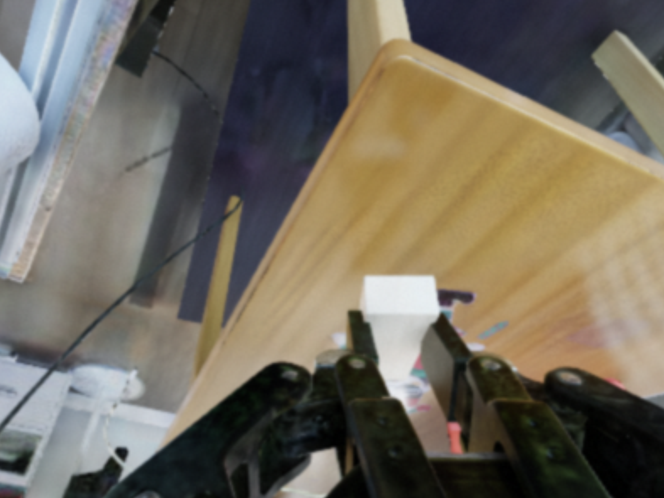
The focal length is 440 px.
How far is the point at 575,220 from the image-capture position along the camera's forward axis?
0.19 m

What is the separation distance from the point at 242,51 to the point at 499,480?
0.69 metres

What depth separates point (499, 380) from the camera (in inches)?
4.54

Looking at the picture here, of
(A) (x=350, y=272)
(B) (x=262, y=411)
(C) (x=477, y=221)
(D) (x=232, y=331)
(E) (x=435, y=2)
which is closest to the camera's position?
(B) (x=262, y=411)

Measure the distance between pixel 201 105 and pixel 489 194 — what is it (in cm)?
111.5

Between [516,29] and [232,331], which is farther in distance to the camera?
[516,29]

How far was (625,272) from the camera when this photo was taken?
21.7cm

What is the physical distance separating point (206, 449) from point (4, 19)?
1.333 ft

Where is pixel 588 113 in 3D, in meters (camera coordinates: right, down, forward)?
(0.423, -0.225, 0.759)

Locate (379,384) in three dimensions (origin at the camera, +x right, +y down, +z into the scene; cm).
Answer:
(1.1, 3.4, 11.1)

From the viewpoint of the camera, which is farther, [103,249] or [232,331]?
[103,249]

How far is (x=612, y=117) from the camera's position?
93.8cm

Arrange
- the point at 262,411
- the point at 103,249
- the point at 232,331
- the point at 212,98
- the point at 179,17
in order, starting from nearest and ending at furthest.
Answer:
the point at 262,411, the point at 232,331, the point at 179,17, the point at 212,98, the point at 103,249

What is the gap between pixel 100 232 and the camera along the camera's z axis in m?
1.49

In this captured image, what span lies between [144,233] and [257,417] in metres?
1.54

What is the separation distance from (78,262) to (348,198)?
1722mm

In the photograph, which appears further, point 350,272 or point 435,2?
point 435,2

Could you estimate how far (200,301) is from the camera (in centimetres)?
112.8

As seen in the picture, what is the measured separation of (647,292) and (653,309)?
18mm

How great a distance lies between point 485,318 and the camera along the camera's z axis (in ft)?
0.80

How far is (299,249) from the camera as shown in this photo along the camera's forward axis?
0.658 ft

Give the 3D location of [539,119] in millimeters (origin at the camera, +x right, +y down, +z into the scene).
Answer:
(70, -45, 156)

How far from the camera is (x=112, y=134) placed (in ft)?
3.96
